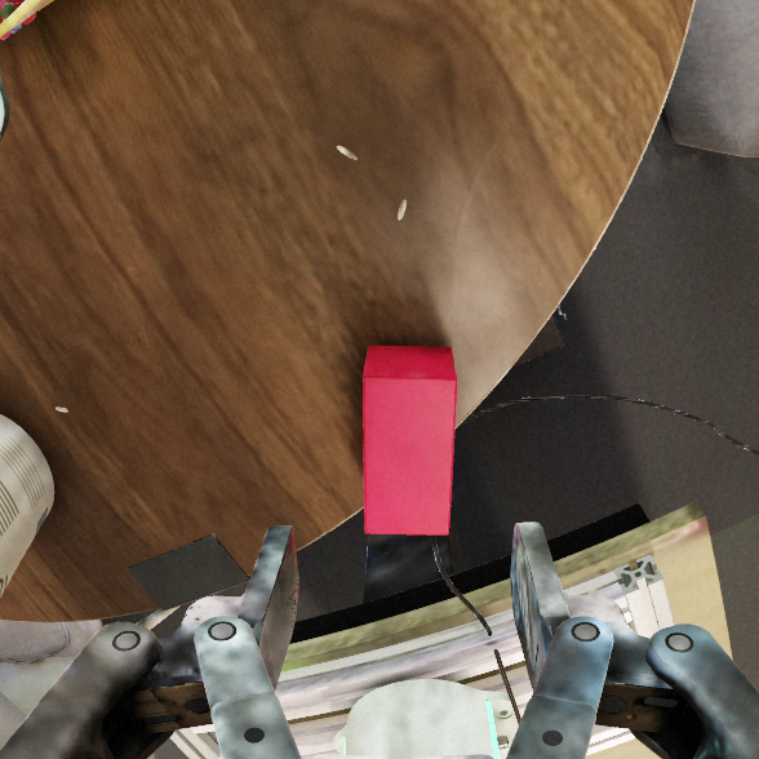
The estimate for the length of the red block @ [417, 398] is 2.5 inches.
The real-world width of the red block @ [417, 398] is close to 1.1 inches.
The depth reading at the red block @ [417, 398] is 7.7 inches.
